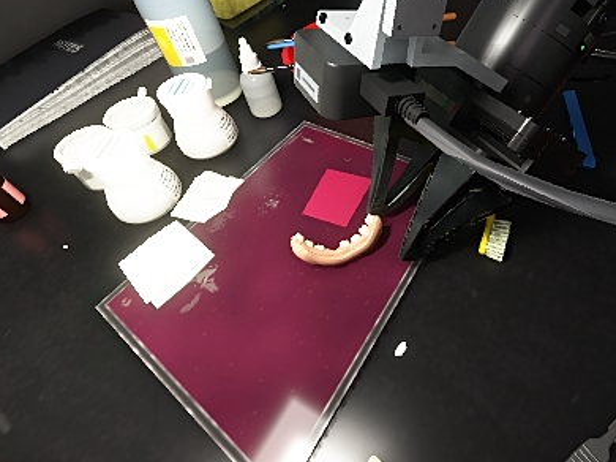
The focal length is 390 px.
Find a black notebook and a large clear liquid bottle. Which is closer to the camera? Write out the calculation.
Black notebook: at (11, 97), depth ≈ 40.3 cm
Large clear liquid bottle: at (184, 2), depth ≈ 30.8 cm
Compare the depths: 30.8 < 40.3
Closer to the camera: large clear liquid bottle
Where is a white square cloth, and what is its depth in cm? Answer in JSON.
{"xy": [172, 244], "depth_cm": 25.5}
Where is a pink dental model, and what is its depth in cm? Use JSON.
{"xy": [370, 241], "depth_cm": 23.3}
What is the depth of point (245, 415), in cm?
18.8
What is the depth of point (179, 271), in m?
0.242
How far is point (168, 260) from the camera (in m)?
0.246
